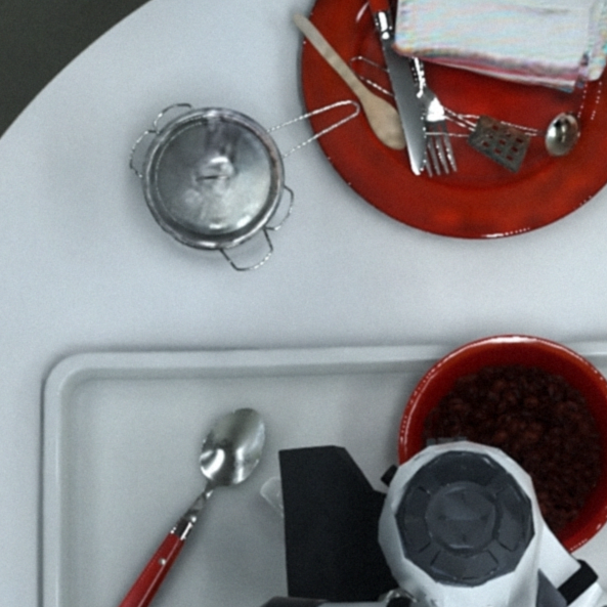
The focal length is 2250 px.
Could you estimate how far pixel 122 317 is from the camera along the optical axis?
1654mm

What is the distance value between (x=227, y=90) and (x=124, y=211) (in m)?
0.119

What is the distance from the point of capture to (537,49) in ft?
5.407

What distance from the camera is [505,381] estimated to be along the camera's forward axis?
1.609m

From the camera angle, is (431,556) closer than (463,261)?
Yes

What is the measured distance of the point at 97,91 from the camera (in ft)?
5.515

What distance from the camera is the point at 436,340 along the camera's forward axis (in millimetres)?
1647

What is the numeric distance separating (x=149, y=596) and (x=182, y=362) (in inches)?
6.57

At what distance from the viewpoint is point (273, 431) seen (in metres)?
1.634

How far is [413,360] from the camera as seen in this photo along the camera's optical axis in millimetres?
1617

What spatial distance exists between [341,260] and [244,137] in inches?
5.24

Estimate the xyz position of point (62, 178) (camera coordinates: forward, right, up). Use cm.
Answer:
(167.1, -17.9, 9.3)

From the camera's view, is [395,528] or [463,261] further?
[463,261]

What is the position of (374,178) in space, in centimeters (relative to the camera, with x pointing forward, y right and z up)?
(164.6, 5.2, 9.2)

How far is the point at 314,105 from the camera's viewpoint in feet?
5.421

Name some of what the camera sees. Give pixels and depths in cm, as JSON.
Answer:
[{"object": "folded cloth", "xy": [500, 1], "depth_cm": 164.7}, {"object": "wooden spoon", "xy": [375, 111], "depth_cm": 166.3}]

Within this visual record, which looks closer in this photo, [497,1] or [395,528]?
[395,528]

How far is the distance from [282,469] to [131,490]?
0.321 metres
